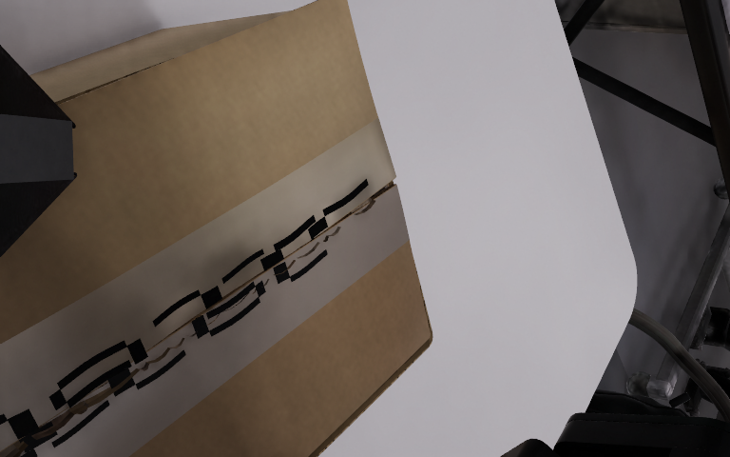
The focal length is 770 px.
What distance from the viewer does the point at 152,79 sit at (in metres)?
0.209

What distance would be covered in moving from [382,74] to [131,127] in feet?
0.817

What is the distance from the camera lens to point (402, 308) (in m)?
0.298

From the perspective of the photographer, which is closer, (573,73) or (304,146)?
(304,146)

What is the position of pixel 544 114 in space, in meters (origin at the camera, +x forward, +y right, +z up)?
(0.575, 0.134, 0.085)

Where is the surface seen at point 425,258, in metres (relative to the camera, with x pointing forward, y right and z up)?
(0.478, 0.037, -0.019)

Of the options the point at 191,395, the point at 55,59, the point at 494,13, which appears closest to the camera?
the point at 191,395

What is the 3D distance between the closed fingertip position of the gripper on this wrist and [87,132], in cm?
3.8

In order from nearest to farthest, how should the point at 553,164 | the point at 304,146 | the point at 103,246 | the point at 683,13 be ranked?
the point at 103,246
the point at 304,146
the point at 553,164
the point at 683,13

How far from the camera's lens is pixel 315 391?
26.4cm

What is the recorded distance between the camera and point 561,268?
61.1cm

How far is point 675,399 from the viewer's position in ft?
4.322

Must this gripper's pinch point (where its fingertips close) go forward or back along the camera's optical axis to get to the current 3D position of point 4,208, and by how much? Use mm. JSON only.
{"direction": "back", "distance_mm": 24}

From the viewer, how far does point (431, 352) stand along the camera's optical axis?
0.489m

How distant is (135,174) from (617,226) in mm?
555

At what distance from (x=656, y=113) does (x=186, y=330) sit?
1.265 m

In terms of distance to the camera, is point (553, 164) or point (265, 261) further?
point (553, 164)

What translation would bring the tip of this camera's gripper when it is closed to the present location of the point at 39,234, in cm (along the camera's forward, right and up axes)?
(2.9, -0.6, -1.8)

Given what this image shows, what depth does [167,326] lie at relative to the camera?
21.9 cm

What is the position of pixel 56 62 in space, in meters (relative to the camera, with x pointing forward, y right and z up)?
(0.296, -0.118, 0.064)

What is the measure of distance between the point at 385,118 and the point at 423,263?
0.311ft

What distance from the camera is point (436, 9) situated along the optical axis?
0.469 m

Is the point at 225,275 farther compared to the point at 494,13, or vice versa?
the point at 494,13

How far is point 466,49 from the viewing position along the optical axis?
1.624 ft

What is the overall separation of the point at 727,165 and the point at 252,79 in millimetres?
1084

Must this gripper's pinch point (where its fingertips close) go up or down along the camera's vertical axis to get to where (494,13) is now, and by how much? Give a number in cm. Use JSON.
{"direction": "up", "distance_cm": 12.7}

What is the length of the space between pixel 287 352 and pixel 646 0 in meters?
1.906
